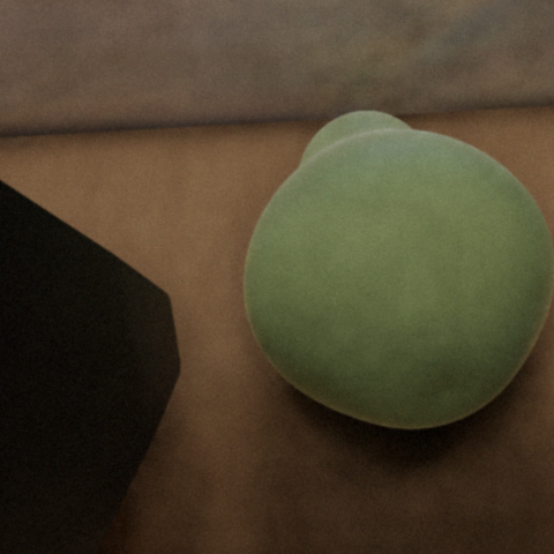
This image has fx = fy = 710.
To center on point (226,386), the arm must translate left.
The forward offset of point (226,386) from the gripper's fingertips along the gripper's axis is 12mm.
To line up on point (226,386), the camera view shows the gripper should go down.
